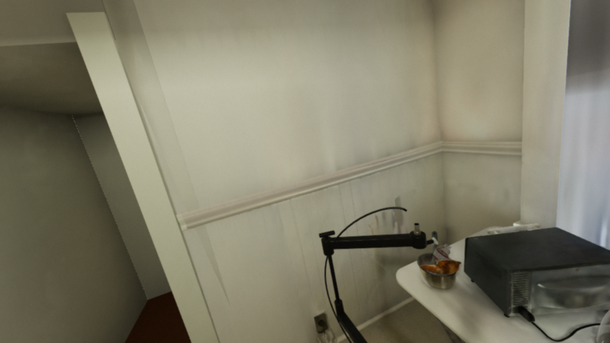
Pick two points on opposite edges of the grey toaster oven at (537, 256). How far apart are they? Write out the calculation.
Real span ≈ 36.3 cm
Edge pixels: (537, 223), (537, 314)
Span in pixels = 314 - 223 = 91 px
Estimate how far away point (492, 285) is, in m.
0.775
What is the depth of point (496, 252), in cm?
77.4
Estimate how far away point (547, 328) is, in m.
0.686
